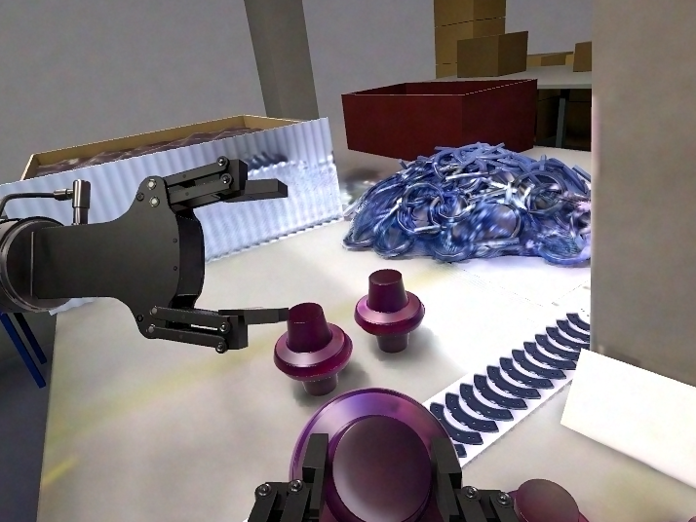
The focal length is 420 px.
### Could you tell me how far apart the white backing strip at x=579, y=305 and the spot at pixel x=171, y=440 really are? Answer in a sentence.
The actual distance between the white backing strip at x=579, y=305 and the spot at pixel x=171, y=440 is close to 48.1 cm.

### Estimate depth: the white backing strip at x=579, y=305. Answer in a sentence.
The camera sees the white backing strip at x=579, y=305 at a depth of 51.7 cm.

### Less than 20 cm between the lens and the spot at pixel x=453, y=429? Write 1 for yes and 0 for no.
0

